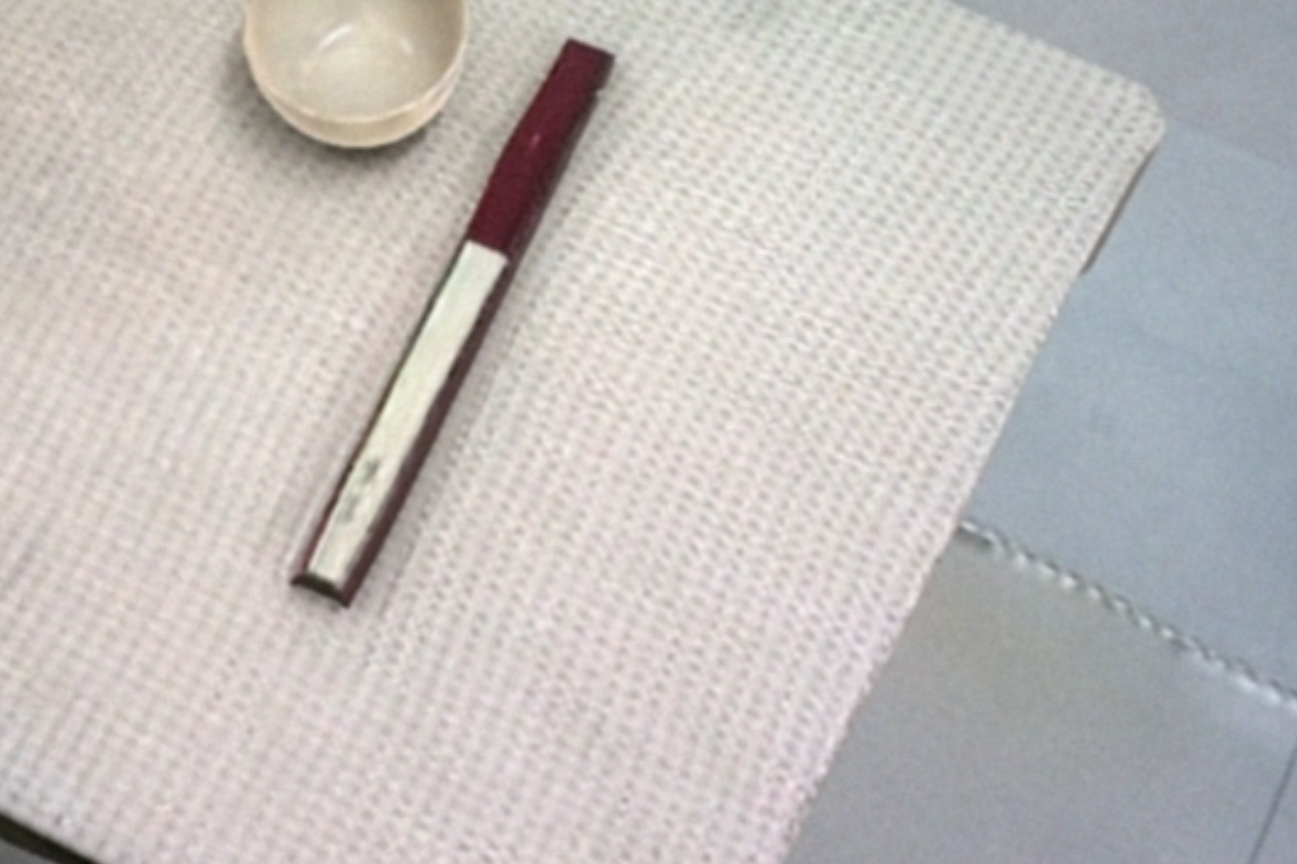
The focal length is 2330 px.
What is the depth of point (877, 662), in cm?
110.6
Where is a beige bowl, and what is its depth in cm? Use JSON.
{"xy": [385, 30], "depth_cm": 124.8}
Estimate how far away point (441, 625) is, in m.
1.11
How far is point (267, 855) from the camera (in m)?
1.07
